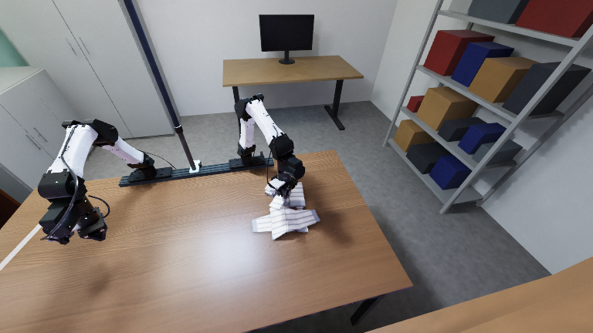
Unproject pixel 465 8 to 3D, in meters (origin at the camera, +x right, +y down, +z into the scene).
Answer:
(1.237, -1.153, 1.577)

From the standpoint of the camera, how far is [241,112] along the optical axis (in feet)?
2.92

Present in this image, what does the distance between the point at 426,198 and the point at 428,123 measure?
0.71 m

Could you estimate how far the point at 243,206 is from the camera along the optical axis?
1.04m

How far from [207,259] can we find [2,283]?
2.295 feet

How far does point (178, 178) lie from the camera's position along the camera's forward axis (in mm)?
1154

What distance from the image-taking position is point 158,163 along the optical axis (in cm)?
231.0

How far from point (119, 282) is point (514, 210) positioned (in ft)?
8.53

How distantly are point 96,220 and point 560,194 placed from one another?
8.464 feet

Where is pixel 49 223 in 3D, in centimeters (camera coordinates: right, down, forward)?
(-66.0, 15.1, 57.6)

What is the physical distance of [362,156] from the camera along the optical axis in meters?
2.50

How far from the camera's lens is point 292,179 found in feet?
3.04

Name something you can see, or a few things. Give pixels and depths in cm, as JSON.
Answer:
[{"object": "sweatshirt", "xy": [286, 213], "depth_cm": 95.9}]

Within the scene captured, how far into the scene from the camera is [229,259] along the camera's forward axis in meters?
0.86

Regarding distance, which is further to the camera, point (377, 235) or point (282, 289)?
point (377, 235)

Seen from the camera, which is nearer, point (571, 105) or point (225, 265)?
point (225, 265)

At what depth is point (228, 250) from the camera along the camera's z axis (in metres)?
0.88

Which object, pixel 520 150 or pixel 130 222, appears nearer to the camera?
pixel 130 222
